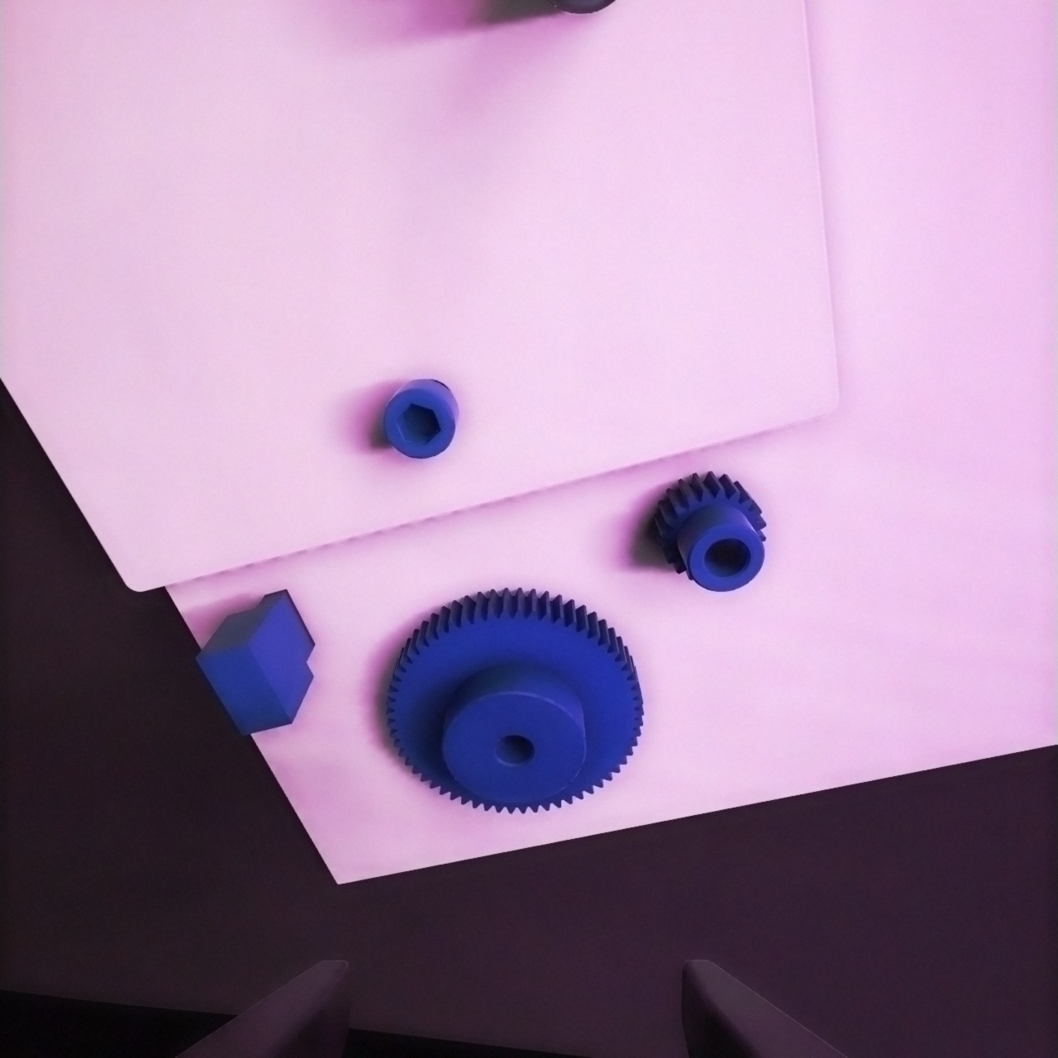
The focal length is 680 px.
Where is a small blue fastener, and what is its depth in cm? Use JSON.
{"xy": [426, 431], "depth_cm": 12.1}
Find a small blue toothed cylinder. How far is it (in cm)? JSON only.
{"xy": [693, 520], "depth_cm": 13.9}
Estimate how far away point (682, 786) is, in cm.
18.8
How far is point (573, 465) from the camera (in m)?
0.134
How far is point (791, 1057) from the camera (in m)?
0.074
